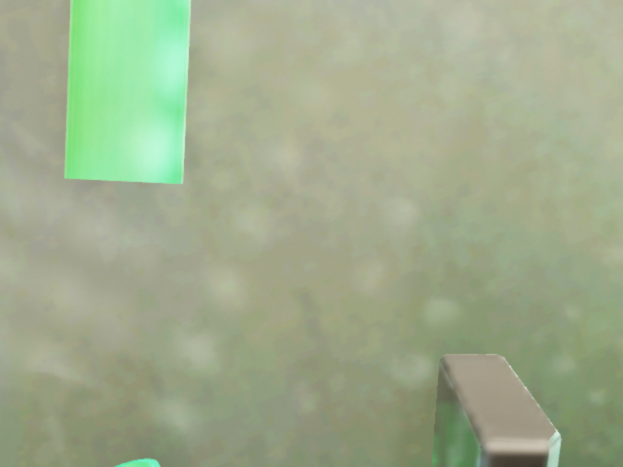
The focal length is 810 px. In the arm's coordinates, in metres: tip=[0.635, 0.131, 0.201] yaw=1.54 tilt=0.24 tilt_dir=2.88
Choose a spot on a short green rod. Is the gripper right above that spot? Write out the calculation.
Short green rod: pixel (105, 37)
Spot straight below the gripper: (206, 286)
Offset right in the image ~ -0.024 m
Offset up in the image ~ 0.064 m
Image right, in the arm's axes = (cos(yaw), sin(yaw)) = (cos(1.54), sin(1.54)) = (0.031, 1.000)
Image up, in the arm's axes = (-sin(yaw), cos(yaw)) = (-1.000, 0.031)
Move = offset right * image right + offset up * image up = -0.024 * (0.031, 1.000) + 0.064 * (-1.000, 0.031) = (-0.065, -0.022) m
Target = tip + move = (0.635, 0.131) + (-0.065, -0.022) = (0.570, 0.109) m
Distance to move = sqrt((-0.065)**2 + (-0.022)**2) = 0.069 m
Lined up (within 0.02 m)? 0.069 >= 0.02, so no
